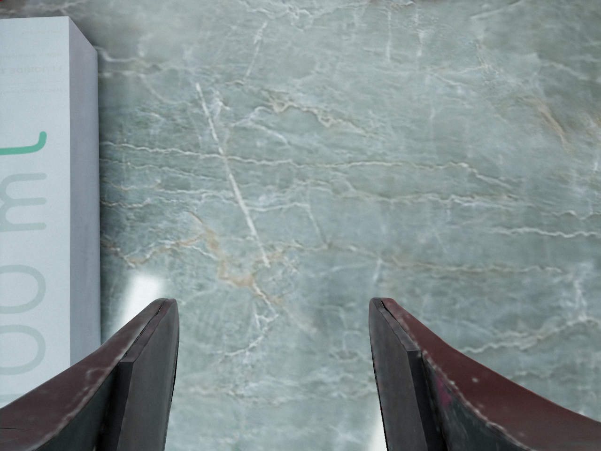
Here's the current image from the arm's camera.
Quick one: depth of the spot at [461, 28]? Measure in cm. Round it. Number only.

28

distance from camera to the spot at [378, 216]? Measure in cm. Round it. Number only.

27

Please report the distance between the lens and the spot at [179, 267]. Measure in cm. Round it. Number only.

27

